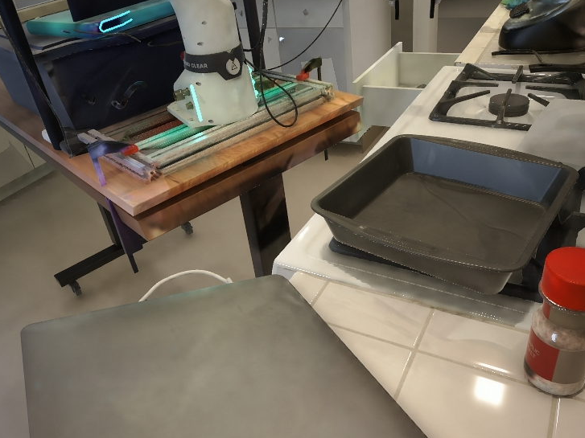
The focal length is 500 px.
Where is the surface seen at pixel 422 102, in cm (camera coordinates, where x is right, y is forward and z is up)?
(24.6, 93.7, 22.0)

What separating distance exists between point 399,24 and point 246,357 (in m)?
2.795

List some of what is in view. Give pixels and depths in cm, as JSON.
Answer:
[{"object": "red capped spice jar", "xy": [560, 345], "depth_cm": 35.9}, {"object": "dark grey baking tray", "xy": [438, 203], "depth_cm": 58.7}, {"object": "burner grate", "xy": [574, 83], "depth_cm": 94.5}]

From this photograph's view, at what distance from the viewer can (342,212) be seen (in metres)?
0.561

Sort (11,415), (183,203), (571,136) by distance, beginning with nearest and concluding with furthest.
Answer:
(571,136)
(183,203)
(11,415)

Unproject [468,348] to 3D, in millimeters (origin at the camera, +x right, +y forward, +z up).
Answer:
(155, 437, -114)

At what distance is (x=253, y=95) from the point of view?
107.0 cm

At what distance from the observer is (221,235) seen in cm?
228.1

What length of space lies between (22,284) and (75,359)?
202.6 cm

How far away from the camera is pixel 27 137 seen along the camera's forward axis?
4.032 ft

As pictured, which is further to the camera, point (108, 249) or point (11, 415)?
point (108, 249)

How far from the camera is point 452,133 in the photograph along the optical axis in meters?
0.821

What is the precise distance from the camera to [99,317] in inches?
16.97

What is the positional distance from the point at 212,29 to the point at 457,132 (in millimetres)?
488

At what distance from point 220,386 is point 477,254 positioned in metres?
0.287

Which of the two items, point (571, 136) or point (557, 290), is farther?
point (571, 136)

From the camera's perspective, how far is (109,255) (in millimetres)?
2048

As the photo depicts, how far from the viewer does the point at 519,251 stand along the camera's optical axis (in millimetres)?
501
